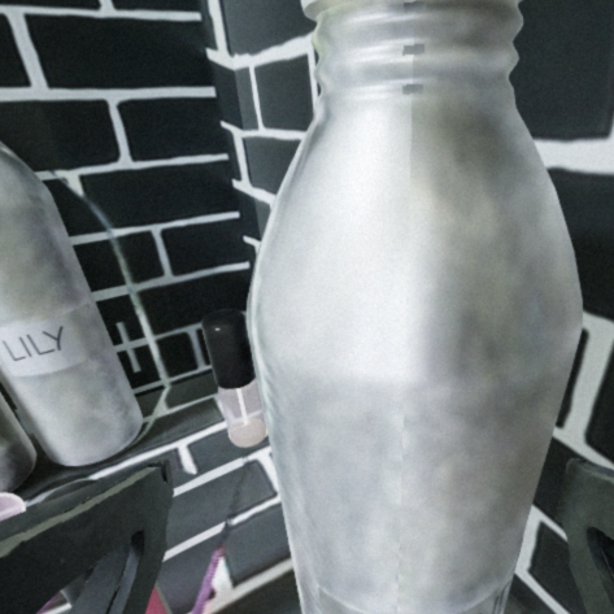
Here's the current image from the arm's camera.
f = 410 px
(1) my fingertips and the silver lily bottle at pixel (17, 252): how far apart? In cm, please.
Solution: 21.3 cm
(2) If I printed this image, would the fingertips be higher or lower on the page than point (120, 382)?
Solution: Lower
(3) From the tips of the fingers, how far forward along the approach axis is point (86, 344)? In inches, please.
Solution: 6.0 in
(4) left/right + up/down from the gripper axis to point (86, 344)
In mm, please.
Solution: Left by 153 mm, then down by 28 mm
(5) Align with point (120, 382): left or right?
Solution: Left
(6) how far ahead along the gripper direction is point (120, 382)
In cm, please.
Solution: 16.9 cm
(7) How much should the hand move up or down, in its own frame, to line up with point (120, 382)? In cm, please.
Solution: Down by 6.1 cm
